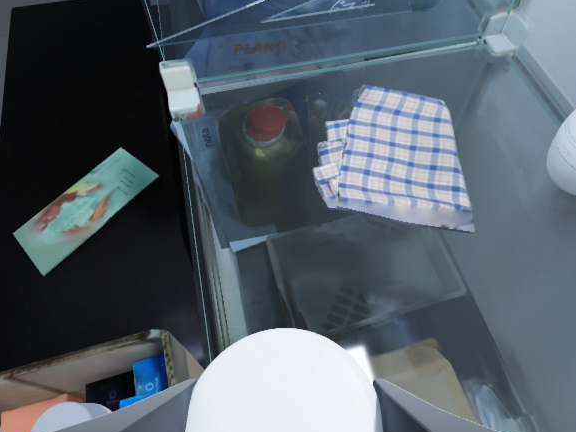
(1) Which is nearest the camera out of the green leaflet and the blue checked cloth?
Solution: The blue checked cloth is nearer the lens.
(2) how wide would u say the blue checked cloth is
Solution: I'd say 10.3 cm.
